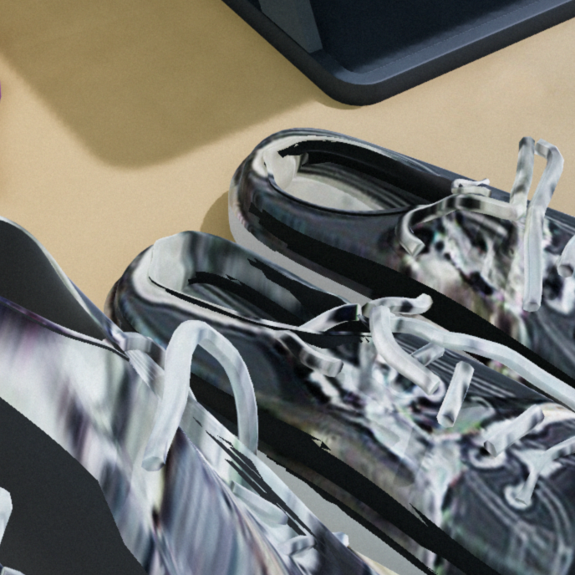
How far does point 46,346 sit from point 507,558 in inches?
6.92

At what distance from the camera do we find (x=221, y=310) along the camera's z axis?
0.557 meters

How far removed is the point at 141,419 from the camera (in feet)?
1.385

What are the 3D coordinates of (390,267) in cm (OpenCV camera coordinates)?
(4.2, -0.8, 58.3)

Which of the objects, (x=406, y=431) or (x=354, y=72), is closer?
(x=406, y=431)

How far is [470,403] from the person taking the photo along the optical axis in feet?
1.724

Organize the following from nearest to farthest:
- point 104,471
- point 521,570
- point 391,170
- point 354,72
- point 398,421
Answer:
point 104,471 < point 521,570 < point 398,421 < point 391,170 < point 354,72

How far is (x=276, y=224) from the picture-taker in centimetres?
60.9

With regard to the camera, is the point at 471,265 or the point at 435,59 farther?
the point at 435,59

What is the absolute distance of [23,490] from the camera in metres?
0.431

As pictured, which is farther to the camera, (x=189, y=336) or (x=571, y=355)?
(x=571, y=355)

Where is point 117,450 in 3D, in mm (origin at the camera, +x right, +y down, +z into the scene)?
(-50, 48, 419)

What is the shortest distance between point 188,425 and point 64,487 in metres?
0.044

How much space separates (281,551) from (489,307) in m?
0.168

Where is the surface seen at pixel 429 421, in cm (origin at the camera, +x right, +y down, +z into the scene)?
(5.2, 4.9, 51.7)

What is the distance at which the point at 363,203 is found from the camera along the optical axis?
63.3cm

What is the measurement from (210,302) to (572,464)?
152 millimetres

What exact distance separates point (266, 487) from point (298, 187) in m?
0.216

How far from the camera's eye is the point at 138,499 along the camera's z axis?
16.45 inches

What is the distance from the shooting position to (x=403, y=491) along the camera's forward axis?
1.625 ft

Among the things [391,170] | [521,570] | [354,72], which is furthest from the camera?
[354,72]

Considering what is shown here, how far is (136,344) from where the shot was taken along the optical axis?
0.438 m

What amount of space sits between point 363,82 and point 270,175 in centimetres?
11.1
